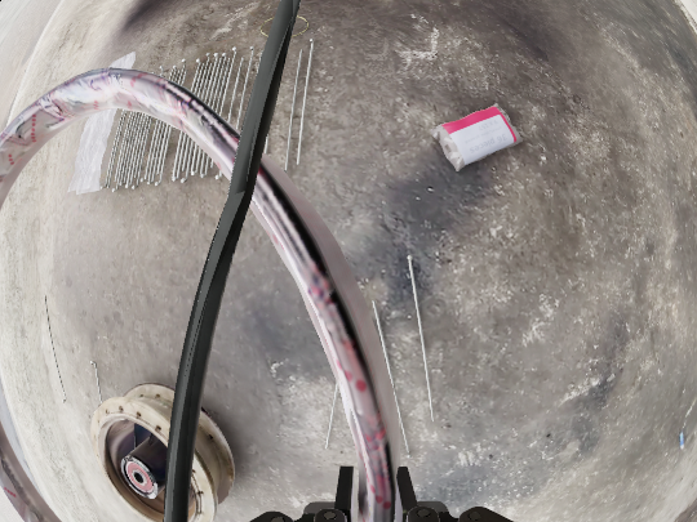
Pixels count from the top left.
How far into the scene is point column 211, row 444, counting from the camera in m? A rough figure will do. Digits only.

0.25

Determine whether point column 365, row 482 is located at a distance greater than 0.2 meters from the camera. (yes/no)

No.

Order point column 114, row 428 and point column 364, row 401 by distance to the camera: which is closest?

point column 364, row 401

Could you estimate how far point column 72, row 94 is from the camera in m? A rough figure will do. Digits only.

0.12

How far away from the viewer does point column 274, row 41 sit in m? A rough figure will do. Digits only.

0.05

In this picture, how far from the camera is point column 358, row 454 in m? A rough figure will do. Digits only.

0.11

